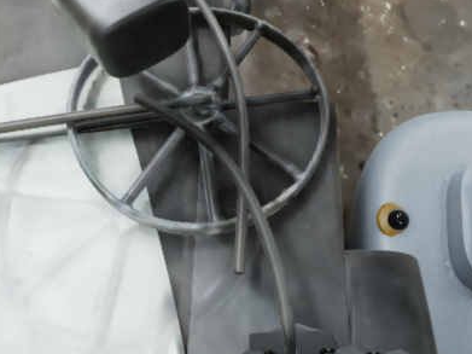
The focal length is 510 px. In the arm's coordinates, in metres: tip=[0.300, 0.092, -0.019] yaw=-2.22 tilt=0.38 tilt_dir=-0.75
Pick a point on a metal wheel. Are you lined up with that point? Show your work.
Metal wheel: pixel (134, 114)
Where the gripper would land: (279, 334)
Offset right in the picture ≈ -0.079 m
Offset up in the picture ≈ 0.125 m
Picture right, in the arm's axes = (cos(yaw), sin(yaw)) = (cos(-2.22), sin(-2.22)) = (-0.605, -0.797)
Picture up, in the arm's axes = (-sin(yaw), cos(yaw)) = (0.797, -0.605)
Move = offset right · picture right + offset up · picture up = -0.079 · (-0.605, -0.797) + 0.125 · (0.797, -0.605) = (0.147, -0.013) m
Goal = tip + move = (0.300, 0.092) + (0.147, -0.013) = (0.447, 0.079) m
Length of the move = √(0.147² + (-0.013)²) = 0.148 m
Lined up (within 0.02 m)? 0.148 ≥ 0.02, so no
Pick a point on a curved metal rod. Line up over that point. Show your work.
Curved metal rod: pixel (240, 106)
Where the gripper would land: (279, 334)
Offset right in the picture ≈ -0.016 m
Offset up in the picture ≈ 0.126 m
Picture right, in the arm's axes = (cos(yaw), sin(yaw)) = (cos(-2.22), sin(-2.22)) = (-0.605, -0.797)
Picture up, in the arm's axes = (-sin(yaw), cos(yaw)) = (0.797, -0.605)
Move = offset right · picture right + offset up · picture up = -0.016 · (-0.605, -0.797) + 0.126 · (0.797, -0.605) = (0.110, -0.063) m
Goal = tip + move = (0.300, 0.092) + (0.110, -0.063) = (0.410, 0.029) m
Length of the move = √(0.110² + (-0.063)²) = 0.127 m
Lined up before moving (within 0.02 m)? 0.127 ≥ 0.02, so no
